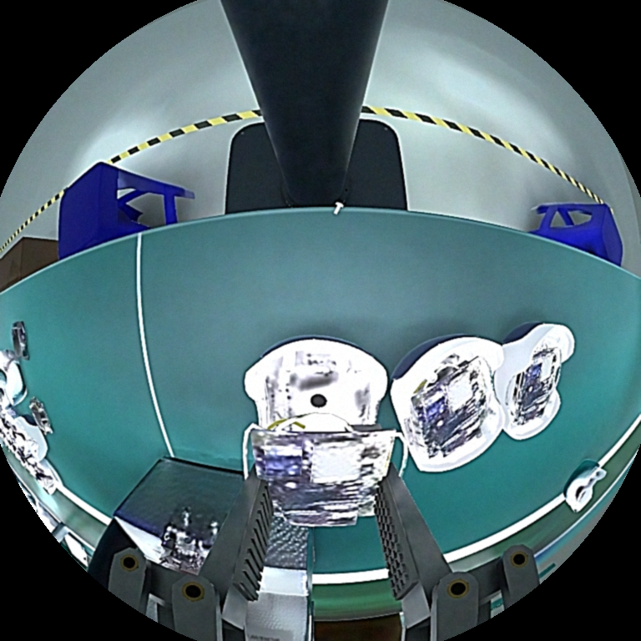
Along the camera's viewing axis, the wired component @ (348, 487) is 7.7 cm out.
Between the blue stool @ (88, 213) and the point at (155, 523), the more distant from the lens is the blue stool @ (88, 213).
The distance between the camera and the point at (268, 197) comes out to 59.4 cm.
